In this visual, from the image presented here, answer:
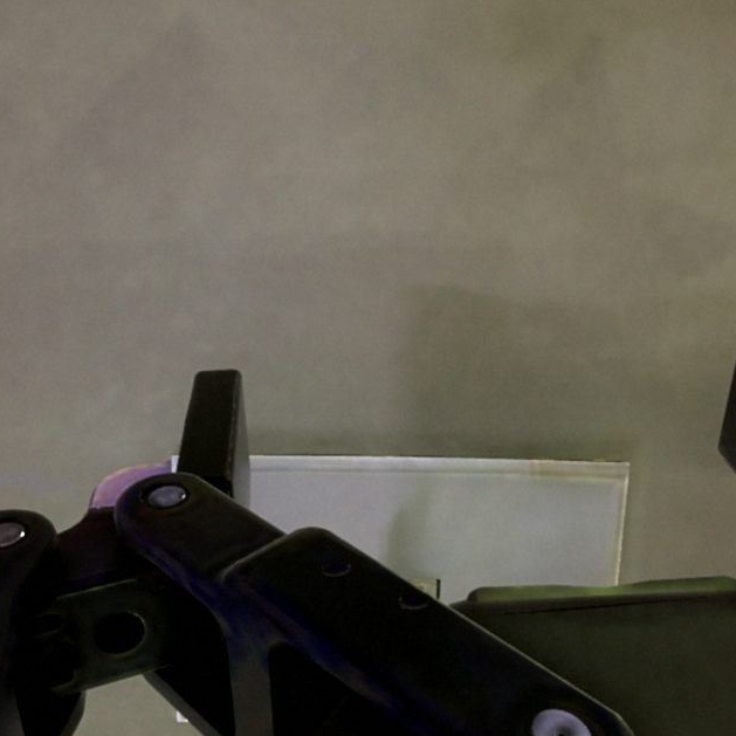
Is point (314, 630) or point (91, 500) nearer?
point (314, 630)

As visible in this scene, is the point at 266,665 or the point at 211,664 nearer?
the point at 266,665

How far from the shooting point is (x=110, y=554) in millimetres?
106

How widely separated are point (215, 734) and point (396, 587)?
0.123 ft

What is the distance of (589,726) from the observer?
0.231ft

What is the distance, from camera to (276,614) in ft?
0.277

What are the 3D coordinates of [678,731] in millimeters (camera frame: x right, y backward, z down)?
(27, -79, 32)

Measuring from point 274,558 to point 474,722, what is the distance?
0.028 m

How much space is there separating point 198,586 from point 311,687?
0.053 feet

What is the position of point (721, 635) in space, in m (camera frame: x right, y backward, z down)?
(0.035, -0.090, 0.027)

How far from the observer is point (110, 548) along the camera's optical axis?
10.7cm

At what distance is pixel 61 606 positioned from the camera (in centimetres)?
10.0

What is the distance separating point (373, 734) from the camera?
0.078 m

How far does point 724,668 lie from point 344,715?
0.036 metres

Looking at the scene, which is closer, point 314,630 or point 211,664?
point 314,630

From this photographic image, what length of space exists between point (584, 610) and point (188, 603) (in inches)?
1.84

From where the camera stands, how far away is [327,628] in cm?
8.1

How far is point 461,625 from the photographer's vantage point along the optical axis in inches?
3.08

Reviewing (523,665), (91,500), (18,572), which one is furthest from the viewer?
(91,500)

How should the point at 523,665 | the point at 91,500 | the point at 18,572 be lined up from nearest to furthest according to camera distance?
the point at 523,665, the point at 18,572, the point at 91,500

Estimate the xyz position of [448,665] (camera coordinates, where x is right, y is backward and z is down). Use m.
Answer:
(0.007, -0.075, 0.025)

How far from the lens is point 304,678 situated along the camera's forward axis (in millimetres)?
93
